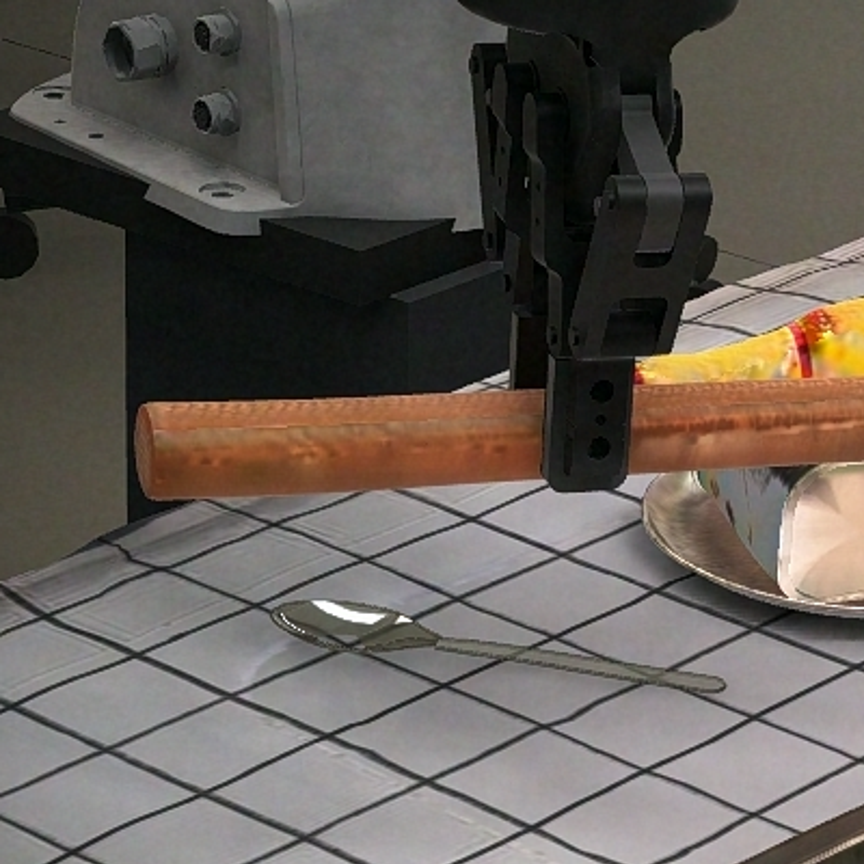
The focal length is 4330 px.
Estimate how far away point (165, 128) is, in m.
1.599
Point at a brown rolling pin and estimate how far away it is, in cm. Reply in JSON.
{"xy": [266, 465], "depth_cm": 110.7}
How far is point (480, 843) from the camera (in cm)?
114.8
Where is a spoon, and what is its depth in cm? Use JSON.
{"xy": [314, 621], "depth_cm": 126.5}
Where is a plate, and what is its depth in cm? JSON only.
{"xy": [672, 528], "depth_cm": 134.0}
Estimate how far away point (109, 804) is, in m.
1.155
